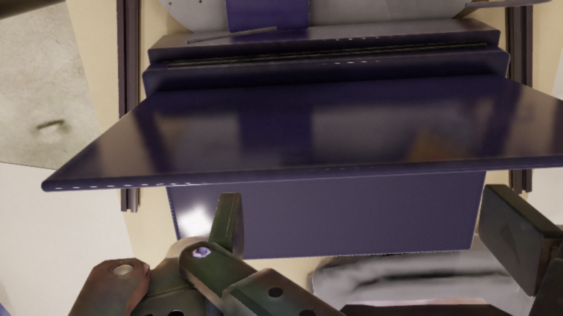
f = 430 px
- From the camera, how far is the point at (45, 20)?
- About 60.2 inches
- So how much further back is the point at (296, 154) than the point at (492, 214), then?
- About 5.5 inches
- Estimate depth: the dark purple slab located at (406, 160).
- About 10.5 inches
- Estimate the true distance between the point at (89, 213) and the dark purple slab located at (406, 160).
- About 74.4 inches
